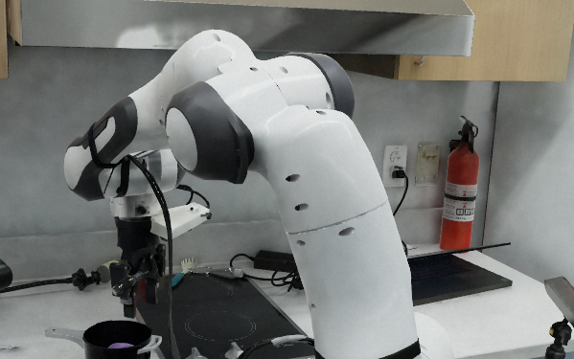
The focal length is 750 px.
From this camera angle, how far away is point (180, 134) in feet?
2.52

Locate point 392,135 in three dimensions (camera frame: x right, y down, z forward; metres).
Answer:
(0.280, -0.117, 2.013)

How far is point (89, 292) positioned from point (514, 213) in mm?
1126

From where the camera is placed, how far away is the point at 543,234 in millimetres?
1942

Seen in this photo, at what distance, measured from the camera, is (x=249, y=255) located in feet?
6.26

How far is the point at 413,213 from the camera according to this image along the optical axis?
2.08 metres

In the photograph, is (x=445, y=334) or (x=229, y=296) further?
(x=229, y=296)

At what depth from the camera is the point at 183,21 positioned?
1.13 metres

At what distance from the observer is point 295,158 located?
72.7 cm

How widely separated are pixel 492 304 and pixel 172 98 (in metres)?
1.15

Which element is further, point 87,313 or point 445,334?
point 87,313

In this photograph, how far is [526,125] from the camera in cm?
198.2

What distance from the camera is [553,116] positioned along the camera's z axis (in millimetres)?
1894

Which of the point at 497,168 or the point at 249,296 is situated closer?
the point at 249,296

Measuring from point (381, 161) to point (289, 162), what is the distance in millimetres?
1312

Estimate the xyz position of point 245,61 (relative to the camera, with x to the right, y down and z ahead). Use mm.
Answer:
(-47, -135, 866)

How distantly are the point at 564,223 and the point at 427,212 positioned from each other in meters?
0.37
